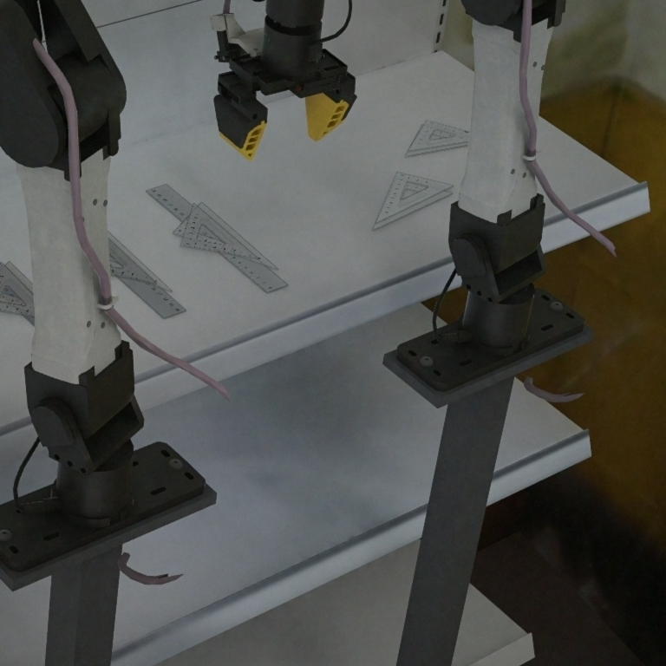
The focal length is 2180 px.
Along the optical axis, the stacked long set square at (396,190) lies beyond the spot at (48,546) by fifty-six centimetres.
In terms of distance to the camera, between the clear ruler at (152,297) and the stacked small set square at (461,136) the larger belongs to the stacked small set square.
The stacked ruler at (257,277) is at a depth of two hundred twenty centimetres.
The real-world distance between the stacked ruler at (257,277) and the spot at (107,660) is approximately forty-four centimetres.
